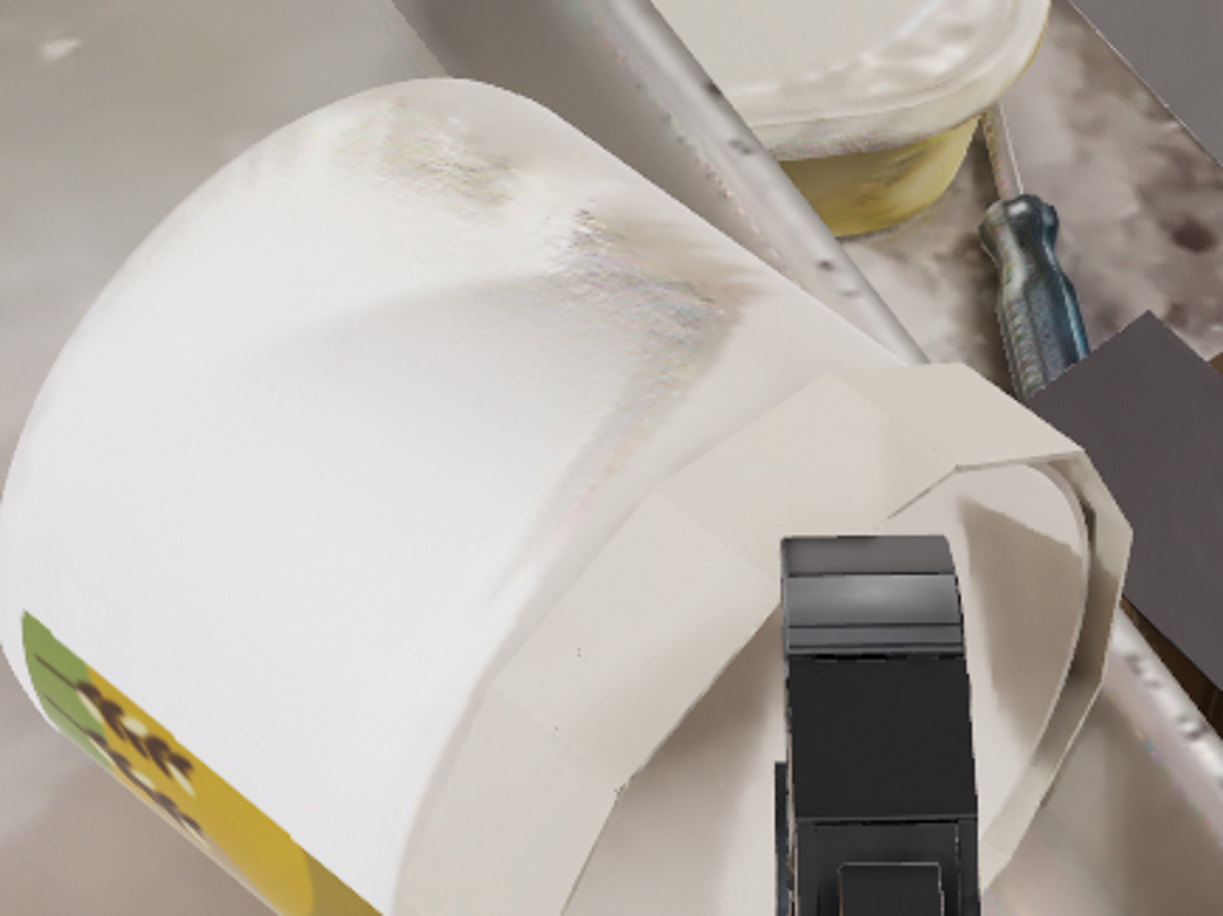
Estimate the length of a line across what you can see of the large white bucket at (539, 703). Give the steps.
Actual size ≈ 14.2 cm
Edges: (271, 910), (800, 287)
Apparent size = √((800 − 271)² + (910 − 287)²) = 817 px
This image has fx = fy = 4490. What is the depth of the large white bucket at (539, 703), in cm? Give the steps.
Depth = focal length × actual size / apparent size = 4490 × 14.2 / 817 = 78.0 cm
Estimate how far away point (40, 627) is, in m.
0.79
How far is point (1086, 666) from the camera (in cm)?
84.6
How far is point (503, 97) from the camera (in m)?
0.82
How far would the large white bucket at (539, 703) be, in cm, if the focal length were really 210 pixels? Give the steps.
Depth = focal length × actual size / apparent size = 210 × 14.2 / 817 = 3.6 cm
